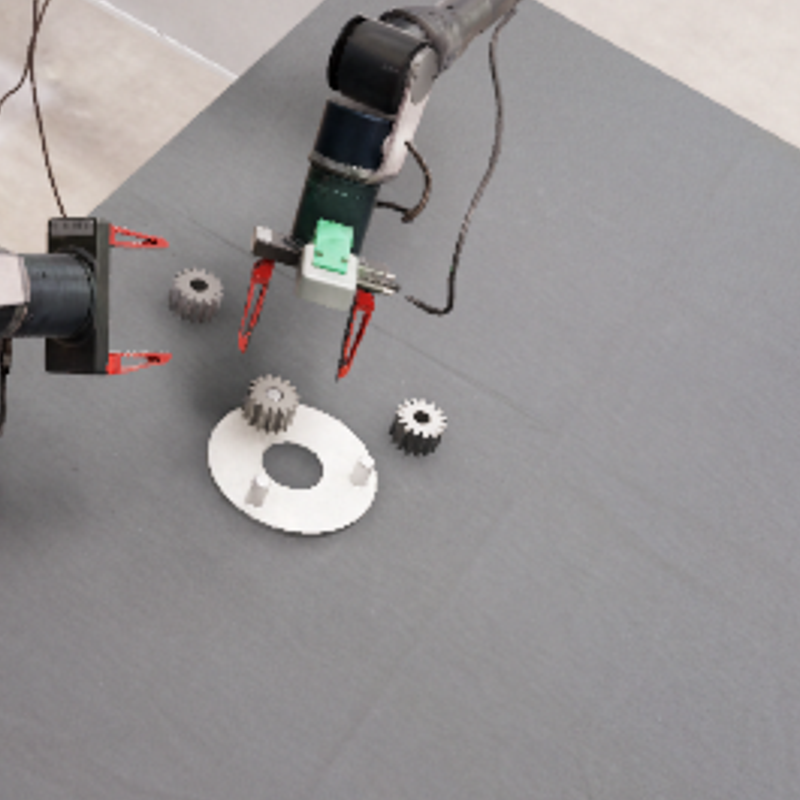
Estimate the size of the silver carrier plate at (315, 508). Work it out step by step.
True span: about 12.9 cm
Edges: (209, 470), (373, 470)
Span in pixels = 373 - 209 = 164 px
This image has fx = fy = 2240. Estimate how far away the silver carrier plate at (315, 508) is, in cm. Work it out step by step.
Depth = focal length * true span / span in pixels = 2240 * 12.9 / 164 = 176.2 cm
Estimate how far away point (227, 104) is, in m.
2.081
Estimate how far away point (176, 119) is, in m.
3.463
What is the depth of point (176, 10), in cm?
287.8
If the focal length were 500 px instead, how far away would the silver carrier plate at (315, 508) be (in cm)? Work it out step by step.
Depth = focal length * true span / span in pixels = 500 * 12.9 / 164 = 39.3 cm
